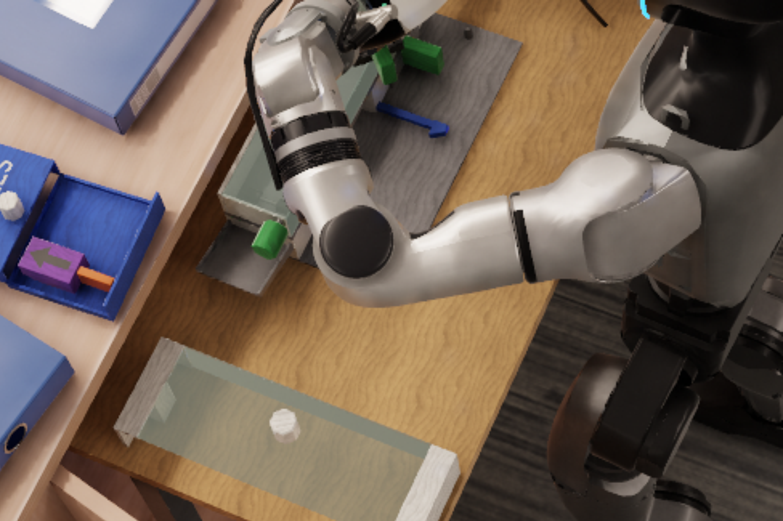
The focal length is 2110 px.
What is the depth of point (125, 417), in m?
1.80
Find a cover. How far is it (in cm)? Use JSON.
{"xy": [186, 396], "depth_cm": 180.1}
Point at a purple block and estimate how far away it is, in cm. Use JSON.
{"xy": [60, 265], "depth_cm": 176.8}
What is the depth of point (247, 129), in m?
1.95
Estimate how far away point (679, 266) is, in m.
1.65
